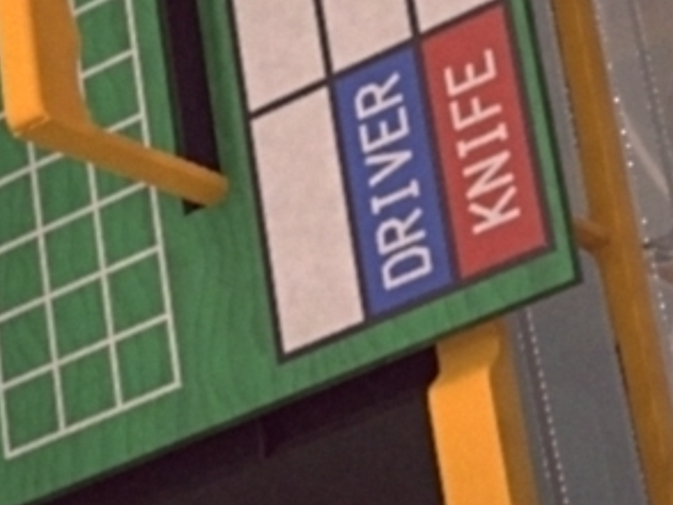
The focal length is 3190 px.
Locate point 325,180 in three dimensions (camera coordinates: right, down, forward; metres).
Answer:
(-0.003, -0.019, 0.829)

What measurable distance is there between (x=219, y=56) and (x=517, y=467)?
0.152 metres

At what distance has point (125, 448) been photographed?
846 millimetres

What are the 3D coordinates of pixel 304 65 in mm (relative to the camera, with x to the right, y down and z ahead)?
(-8, -49, 843)

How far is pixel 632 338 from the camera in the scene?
88.2cm

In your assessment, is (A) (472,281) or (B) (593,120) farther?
(B) (593,120)

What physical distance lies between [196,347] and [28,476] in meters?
0.063

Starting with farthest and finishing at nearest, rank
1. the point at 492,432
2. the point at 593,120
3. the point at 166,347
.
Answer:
the point at 593,120, the point at 166,347, the point at 492,432

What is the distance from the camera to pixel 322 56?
33.07 inches

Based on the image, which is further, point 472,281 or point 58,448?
point 58,448

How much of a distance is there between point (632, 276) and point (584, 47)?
7.3 centimetres

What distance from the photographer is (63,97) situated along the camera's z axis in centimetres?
80.7

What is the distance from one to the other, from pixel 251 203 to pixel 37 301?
0.246ft

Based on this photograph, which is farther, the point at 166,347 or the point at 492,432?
the point at 166,347

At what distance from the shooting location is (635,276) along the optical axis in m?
0.892

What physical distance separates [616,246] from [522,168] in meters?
0.109

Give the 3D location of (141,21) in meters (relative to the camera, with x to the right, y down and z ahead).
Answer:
(-0.054, -0.064, 0.882)

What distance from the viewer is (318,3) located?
2.774 feet

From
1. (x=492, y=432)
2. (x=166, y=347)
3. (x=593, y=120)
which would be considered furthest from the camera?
(x=593, y=120)

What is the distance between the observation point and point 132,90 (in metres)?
0.878

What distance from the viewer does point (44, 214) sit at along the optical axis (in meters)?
0.885

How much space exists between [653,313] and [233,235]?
0.129 meters

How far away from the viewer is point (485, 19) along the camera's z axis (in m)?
0.810
